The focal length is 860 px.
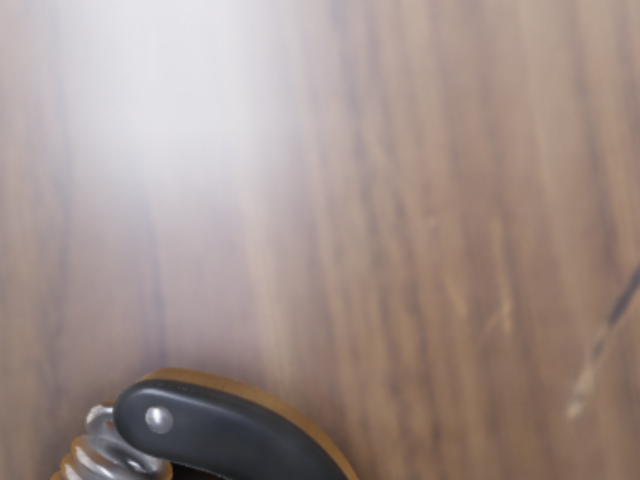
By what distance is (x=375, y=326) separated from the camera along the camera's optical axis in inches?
5.52

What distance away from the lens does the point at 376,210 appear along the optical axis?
0.140m

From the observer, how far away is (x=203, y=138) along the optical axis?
141 mm

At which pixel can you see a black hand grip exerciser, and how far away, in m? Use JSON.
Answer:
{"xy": [131, 453], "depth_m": 0.137}

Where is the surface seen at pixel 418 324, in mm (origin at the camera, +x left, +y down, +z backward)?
(-16, 14, -140)

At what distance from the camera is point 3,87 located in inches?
5.59

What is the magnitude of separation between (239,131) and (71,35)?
0.031 metres

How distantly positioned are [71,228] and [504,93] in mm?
74

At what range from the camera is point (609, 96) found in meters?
0.139

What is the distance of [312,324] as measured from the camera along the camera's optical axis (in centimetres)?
14.1

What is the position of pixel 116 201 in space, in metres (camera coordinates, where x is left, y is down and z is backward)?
(0.033, -0.006, -0.142)

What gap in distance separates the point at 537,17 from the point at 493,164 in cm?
2.5

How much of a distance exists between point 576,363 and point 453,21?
0.059 m

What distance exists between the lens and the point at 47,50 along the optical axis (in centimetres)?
14.2

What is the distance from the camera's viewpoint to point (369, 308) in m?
0.140
